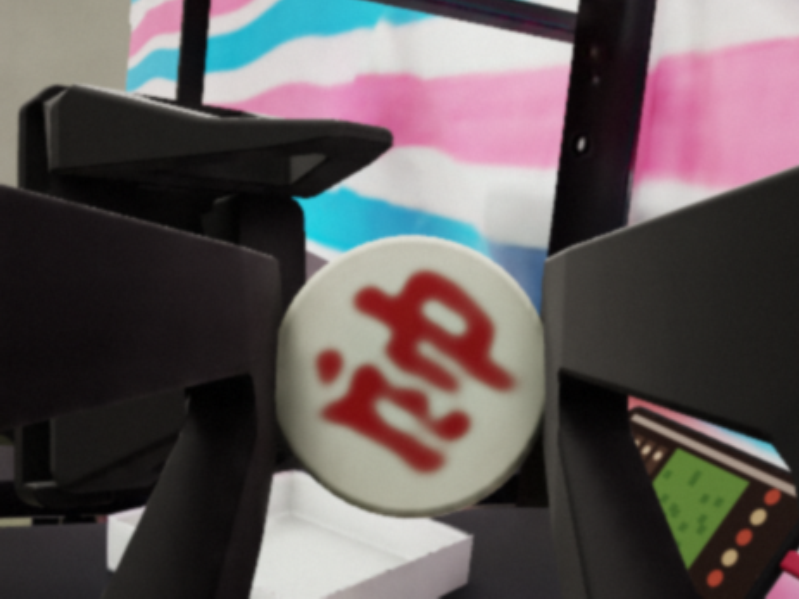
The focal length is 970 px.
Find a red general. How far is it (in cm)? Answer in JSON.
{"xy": [415, 353], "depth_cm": 9.0}
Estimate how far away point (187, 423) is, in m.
0.080
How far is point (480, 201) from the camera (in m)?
0.811
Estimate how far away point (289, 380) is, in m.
0.090
